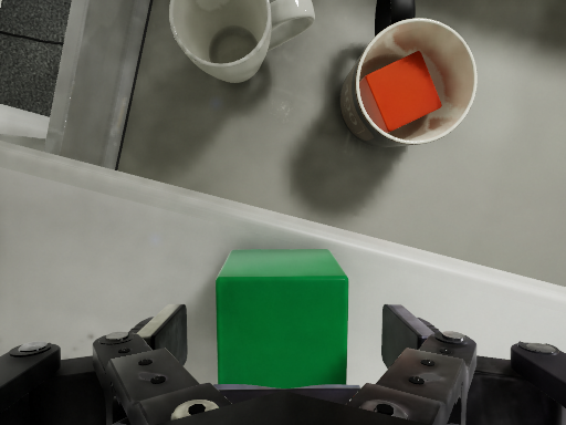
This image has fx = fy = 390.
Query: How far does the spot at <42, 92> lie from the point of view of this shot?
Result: roughly 104.0 cm
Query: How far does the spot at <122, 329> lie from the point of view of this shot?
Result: roughly 19.2 cm
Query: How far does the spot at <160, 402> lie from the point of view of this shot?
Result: roughly 5.6 cm
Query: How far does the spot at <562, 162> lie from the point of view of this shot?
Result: roughly 38.4 cm
